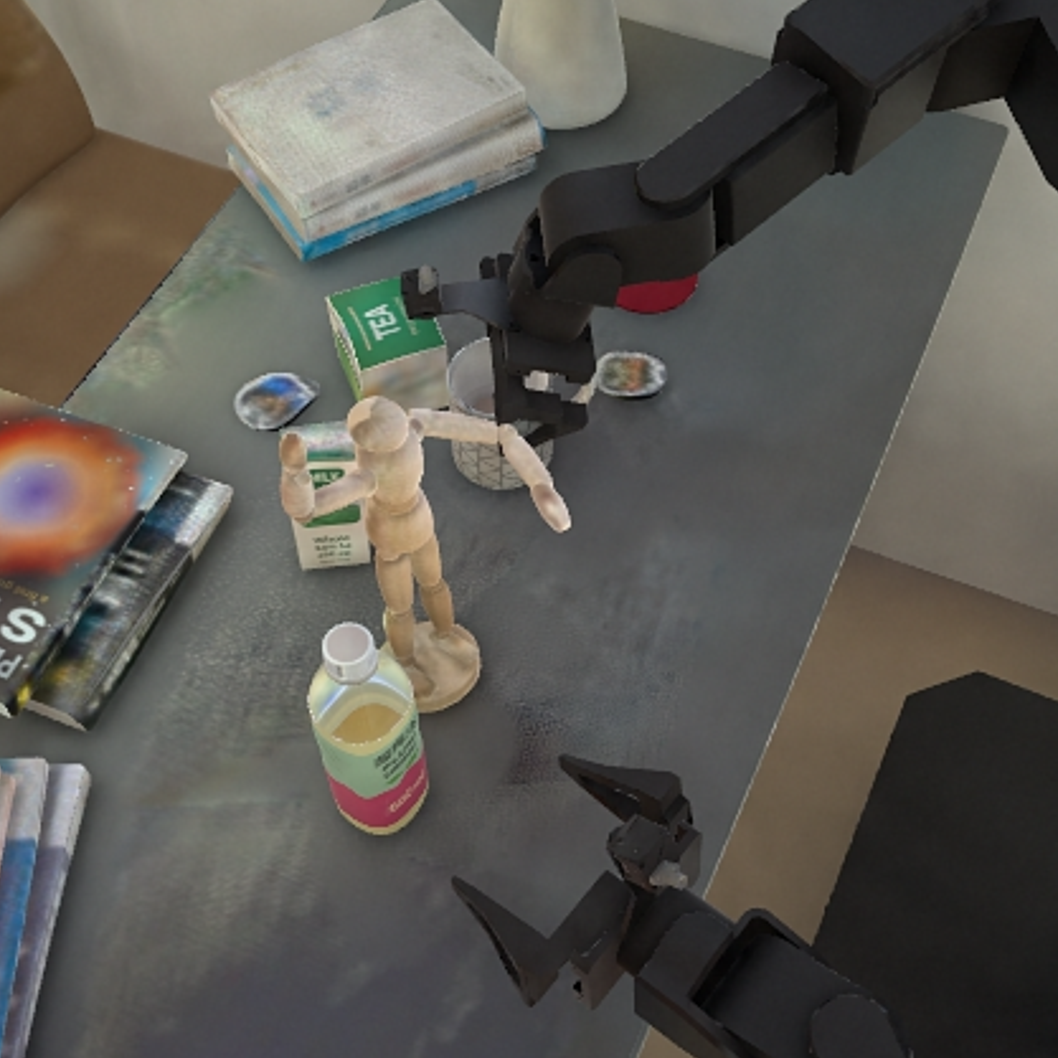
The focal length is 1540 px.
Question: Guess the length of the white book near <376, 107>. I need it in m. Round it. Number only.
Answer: 0.2

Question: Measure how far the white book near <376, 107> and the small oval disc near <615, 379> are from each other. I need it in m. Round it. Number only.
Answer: 0.3

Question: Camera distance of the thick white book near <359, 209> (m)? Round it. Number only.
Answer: 1.3

